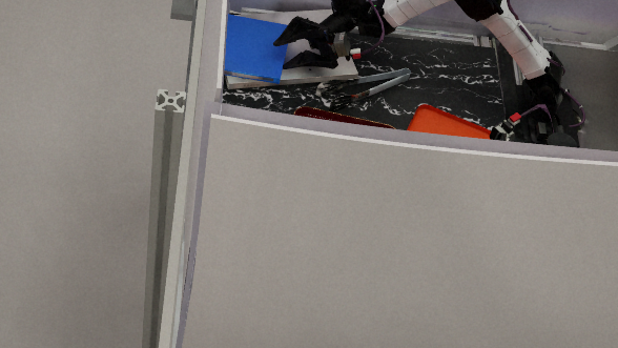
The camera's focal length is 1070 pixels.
(1) Please determine how far apart the spot at pixel (408, 323) and the spot at pixel (23, 196) are.
A. 6.28 m
B. 1.94 m
C. 3.49 m
D. 1.08 m
Solution: B
(2) From where this photo was taken, how far away is the spot at pixel (408, 323)?
A. 0.42 m
B. 1.38 m
C. 0.76 m
D. 2.51 m
Solution: B
(3) Along the viewing direction, how far away is the spot at pixel (68, 141)?
A. 3.22 m
B. 1.55 m
Solution: A
(4) Which has the larger distance to the camera, the spot at pixel (99, 64) or the spot at pixel (21, 294)?
A. the spot at pixel (21, 294)
B. the spot at pixel (99, 64)
Solution: B
(5) Is the spot at pixel (369, 3) farther from the camera than the spot at pixel (23, 196), or is it the other way around?
A. the spot at pixel (369, 3)
B. the spot at pixel (23, 196)
Solution: B
